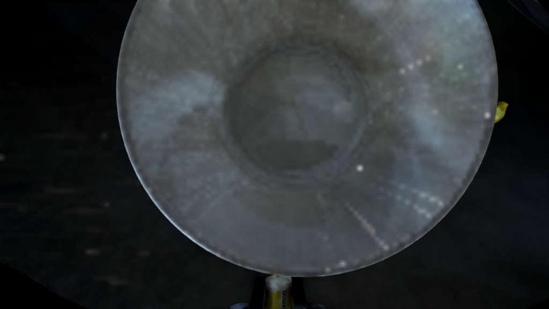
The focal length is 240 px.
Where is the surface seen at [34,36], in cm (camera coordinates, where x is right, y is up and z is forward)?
(-18.0, 8.8, 18.0)

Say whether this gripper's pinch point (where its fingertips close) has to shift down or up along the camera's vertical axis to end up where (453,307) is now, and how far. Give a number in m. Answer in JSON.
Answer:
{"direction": "down", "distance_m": 0.022}

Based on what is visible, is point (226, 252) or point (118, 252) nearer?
point (226, 252)

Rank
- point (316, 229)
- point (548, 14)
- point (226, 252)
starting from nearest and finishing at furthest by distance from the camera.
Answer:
point (548, 14)
point (226, 252)
point (316, 229)

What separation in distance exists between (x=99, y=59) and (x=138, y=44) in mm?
107

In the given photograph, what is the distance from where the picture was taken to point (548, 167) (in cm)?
18.0

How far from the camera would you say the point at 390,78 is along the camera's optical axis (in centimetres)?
15.2

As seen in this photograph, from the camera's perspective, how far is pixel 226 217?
0.120 metres

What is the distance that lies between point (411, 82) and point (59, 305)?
0.163 meters

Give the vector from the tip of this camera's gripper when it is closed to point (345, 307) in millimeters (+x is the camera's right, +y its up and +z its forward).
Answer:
(50, -22, 17)

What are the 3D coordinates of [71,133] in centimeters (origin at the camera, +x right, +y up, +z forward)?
(-15.2, 1.5, 18.0)

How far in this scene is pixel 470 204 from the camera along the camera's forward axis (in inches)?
7.09

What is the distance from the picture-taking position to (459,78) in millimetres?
114

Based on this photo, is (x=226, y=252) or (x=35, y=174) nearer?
(x=226, y=252)

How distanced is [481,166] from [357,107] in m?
0.106

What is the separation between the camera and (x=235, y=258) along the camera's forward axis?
0.324 ft

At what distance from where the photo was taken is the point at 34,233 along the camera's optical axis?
7.04 inches

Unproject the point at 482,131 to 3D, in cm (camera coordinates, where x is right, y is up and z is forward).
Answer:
(8.8, 1.0, 10.2)

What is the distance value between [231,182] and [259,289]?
0.219 ft

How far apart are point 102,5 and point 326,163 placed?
8.06 inches

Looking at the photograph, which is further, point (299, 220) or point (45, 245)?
point (45, 245)

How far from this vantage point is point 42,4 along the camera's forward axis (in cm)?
18.1

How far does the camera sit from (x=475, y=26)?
0.340 feet

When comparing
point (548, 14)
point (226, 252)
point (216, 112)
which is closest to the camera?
point (548, 14)

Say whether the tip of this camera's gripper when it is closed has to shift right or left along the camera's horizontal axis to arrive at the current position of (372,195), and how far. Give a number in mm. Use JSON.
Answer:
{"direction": "right", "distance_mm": 52}

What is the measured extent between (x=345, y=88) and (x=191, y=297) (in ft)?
0.626

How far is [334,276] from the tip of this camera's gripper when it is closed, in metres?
0.045
